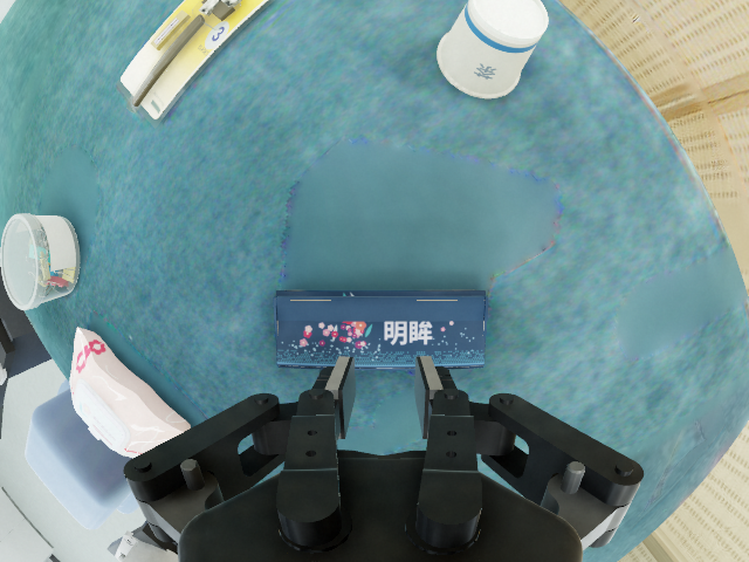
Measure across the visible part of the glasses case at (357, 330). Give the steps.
True span ≈ 15.4 cm
Opposite edges: (275, 330), (486, 330)
Span in the image = 486 - 275 = 211 px
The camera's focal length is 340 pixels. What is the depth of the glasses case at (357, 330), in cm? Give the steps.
Distance from the camera = focal length · true span / span in the image = 340 · 15.4 / 211 = 24.8 cm
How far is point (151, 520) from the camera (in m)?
0.058
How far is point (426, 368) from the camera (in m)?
0.135
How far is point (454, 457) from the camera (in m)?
0.068
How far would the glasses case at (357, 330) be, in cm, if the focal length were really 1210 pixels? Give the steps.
Distance from the camera = focal length · true span / span in the image = 1210 · 15.4 / 211 = 88.3 cm
